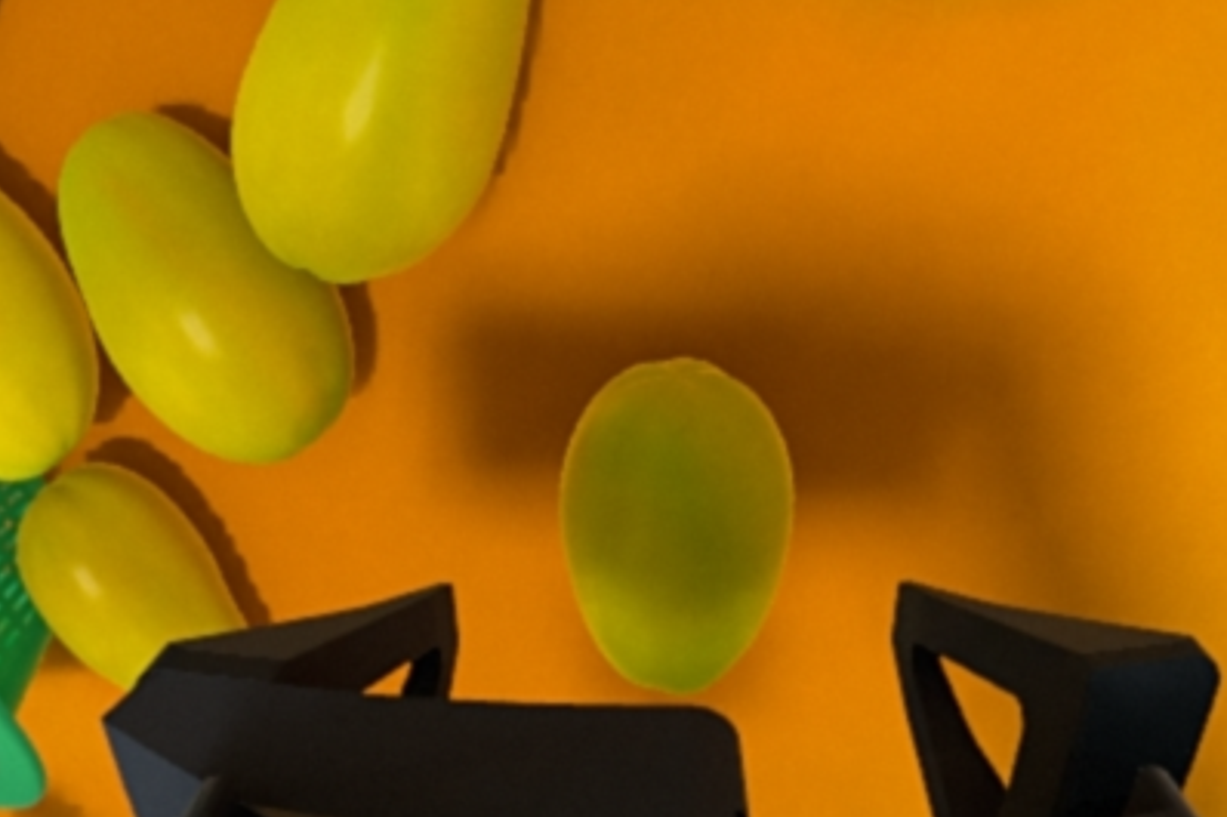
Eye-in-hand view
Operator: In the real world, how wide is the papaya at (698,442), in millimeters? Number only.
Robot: 59
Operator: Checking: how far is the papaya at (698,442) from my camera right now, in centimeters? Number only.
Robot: 21.2
